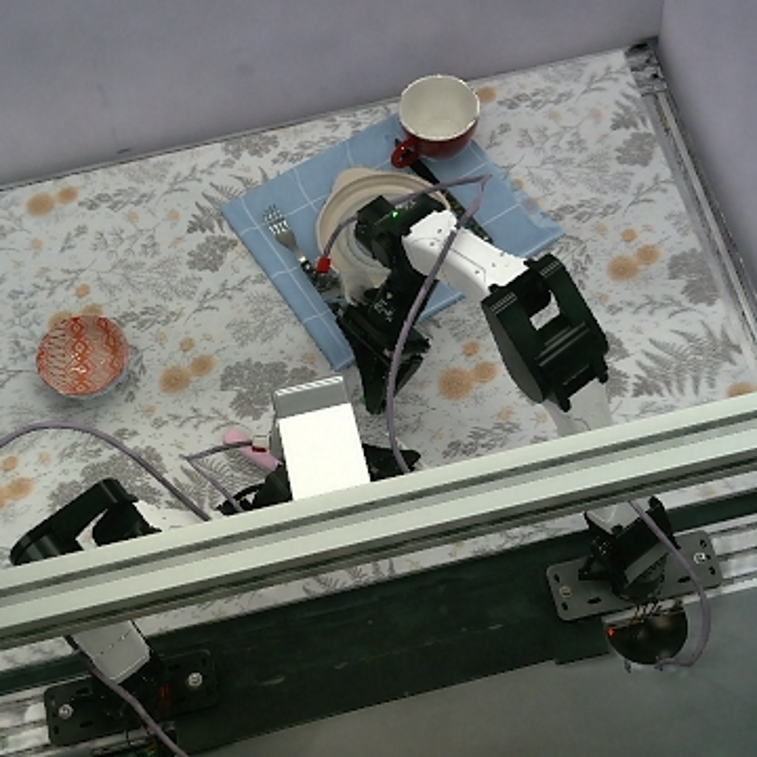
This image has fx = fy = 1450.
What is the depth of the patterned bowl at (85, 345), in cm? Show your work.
Physical size ≈ 11.0 cm
Opposite edges: (42, 341), (123, 368)
Size in pixels = sqrt((123 - 42)^2 + (368 - 341)^2) = 85 px
Depth = focal length * physical size / size in pixels = 1450 * 11.0 / 85 = 187.6 cm
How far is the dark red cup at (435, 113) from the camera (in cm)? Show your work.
Physical size ≈ 12.3 cm
Opposite edges: (435, 75), (435, 161)
Size in pixels = 161 - 75 = 86 px
Depth = focal length * physical size / size in pixels = 1450 * 12.3 / 86 = 207.4 cm
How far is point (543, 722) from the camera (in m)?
1.660
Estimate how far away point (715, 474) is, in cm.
71.7
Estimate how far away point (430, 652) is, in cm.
170.3
